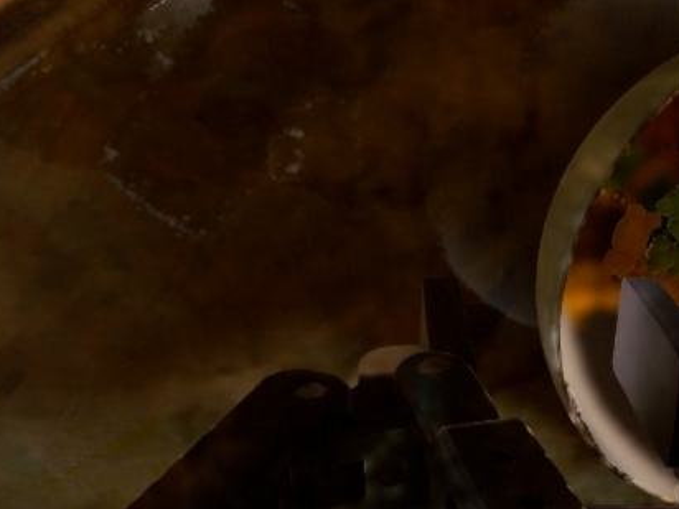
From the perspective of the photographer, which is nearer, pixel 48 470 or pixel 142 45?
pixel 142 45

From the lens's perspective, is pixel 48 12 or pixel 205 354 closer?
pixel 48 12

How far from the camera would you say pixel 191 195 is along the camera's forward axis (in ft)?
0.688

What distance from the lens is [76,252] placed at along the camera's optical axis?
210 mm

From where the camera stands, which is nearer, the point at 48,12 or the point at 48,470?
the point at 48,12

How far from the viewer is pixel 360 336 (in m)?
0.231

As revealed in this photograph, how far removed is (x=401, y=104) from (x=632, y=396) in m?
0.094

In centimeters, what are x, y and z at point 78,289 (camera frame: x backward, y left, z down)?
(-21.4, 6.5, 0.9)

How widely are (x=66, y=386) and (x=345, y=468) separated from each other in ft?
0.410

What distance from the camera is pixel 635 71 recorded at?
0.216 m

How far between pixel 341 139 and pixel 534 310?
7.7cm

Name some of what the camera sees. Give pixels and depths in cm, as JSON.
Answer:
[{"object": "green gummy bear", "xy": [655, 261], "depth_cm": 22.6}, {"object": "orange gummy bear", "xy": [635, 224], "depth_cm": 22.1}]

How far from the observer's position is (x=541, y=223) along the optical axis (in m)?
0.228

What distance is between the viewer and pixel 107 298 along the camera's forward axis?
216 millimetres

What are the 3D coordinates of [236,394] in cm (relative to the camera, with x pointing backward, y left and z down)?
(-23.1, 2.8, 3.9)

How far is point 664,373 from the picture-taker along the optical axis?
137 millimetres

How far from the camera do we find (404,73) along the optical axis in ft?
0.680

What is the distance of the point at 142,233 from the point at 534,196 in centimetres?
10.4
